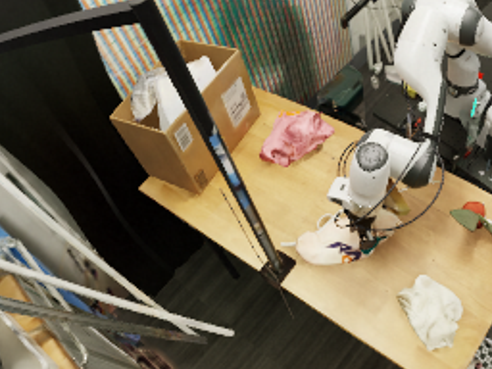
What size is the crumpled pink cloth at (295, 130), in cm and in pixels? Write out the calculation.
Physical span ≈ 26.2 cm
Edge pixels: (259, 158), (321, 111)
Apparent span = √((321 − 259)² + (158 − 111)²) = 78 px
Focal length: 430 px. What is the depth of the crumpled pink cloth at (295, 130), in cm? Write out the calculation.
Distance = focal length × physical span ÷ apparent span = 430 × 26.2 ÷ 78 = 144.4 cm
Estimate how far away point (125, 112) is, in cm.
130.1
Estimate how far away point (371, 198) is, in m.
0.912
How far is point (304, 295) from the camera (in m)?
1.164
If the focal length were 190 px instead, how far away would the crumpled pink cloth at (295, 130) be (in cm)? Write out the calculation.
Distance = focal length × physical span ÷ apparent span = 190 × 26.2 ÷ 78 = 63.8 cm
